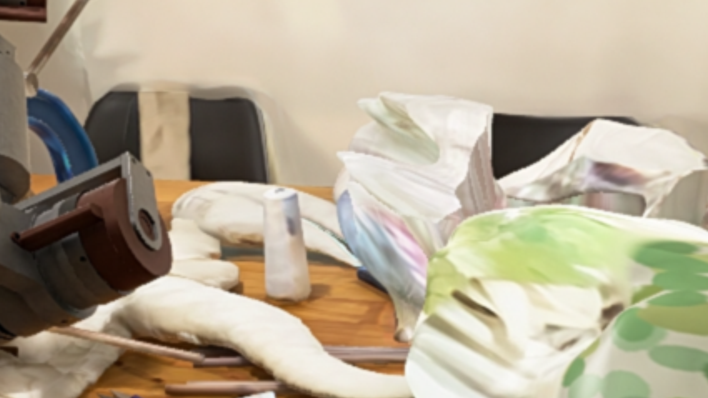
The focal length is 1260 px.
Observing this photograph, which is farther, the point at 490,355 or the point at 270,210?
the point at 270,210

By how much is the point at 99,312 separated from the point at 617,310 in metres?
0.545

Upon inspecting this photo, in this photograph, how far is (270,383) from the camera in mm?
1135

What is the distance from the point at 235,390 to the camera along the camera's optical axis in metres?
1.131

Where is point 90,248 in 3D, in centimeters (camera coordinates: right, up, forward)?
(-17.5, -3.3, 84.3)

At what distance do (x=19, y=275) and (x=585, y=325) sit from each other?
0.456 metres

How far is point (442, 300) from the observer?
103.4 cm

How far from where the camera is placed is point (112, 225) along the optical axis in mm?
839

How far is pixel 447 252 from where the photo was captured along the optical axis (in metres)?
1.050

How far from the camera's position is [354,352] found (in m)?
1.187

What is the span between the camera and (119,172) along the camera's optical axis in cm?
89.4

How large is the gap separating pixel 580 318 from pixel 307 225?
1.690 feet

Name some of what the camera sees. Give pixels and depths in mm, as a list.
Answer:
- thin rod (107, 338): 1157 mm
- blue eyelet press (80, 157): 1449 mm
- green leaf print fabric (703, 367): 944 mm
- white thread cone (292, 290): 1324 mm

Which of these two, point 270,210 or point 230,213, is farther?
point 230,213

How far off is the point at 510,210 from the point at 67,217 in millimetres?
424

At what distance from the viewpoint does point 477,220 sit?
1.098 meters

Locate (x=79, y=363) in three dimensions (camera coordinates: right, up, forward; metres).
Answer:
(-0.259, -0.155, 1.189)

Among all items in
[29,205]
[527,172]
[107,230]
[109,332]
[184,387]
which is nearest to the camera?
[107,230]
